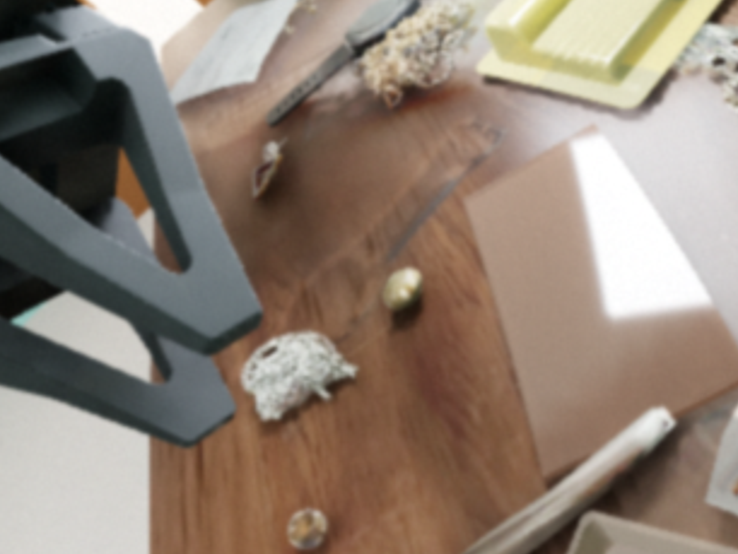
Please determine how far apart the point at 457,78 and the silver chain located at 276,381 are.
about 14.6 centimeters
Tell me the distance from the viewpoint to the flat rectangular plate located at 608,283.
about 20.3 centimeters
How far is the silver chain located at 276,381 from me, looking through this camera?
about 25.9 centimeters
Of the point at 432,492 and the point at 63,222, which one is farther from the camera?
the point at 432,492
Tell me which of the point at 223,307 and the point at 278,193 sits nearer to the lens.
the point at 223,307
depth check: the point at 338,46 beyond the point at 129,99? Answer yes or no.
yes
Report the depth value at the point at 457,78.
about 31.5 centimeters
